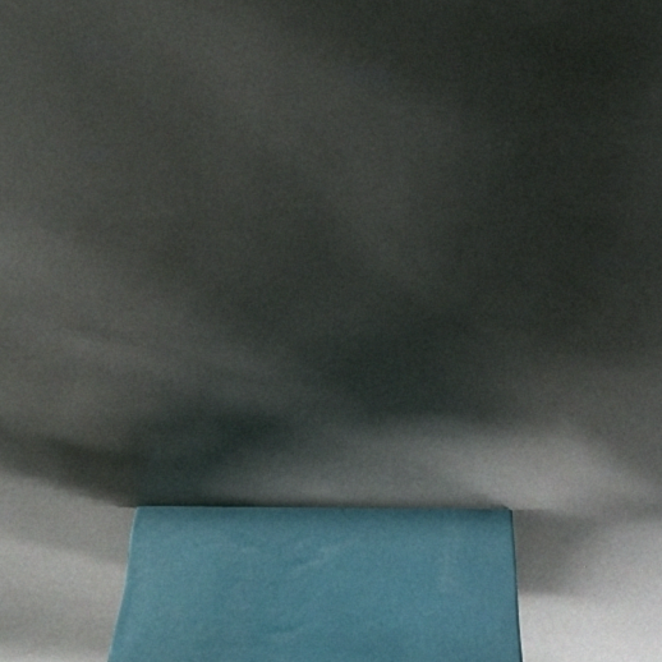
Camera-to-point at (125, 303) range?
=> 8.6 centimetres from the camera.
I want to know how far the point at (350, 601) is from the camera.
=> 13.3 centimetres or so.
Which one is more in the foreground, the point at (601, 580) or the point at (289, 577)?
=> The point at (289, 577) is closer to the camera.
